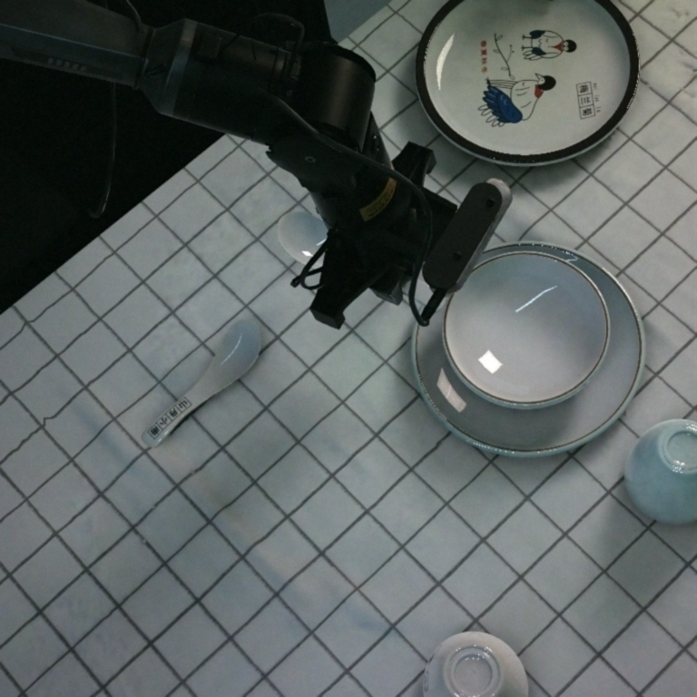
| nearest to cam (the plain pale bowl at x=553, y=313|the surface at x=186, y=145) | the plain pale bowl at x=553, y=313 |
| farther item, the surface at x=63, y=181 vs the spoon at x=237, y=363 | the surface at x=63, y=181 |
| the surface at x=498, y=649 camera distance | 91.7 cm |
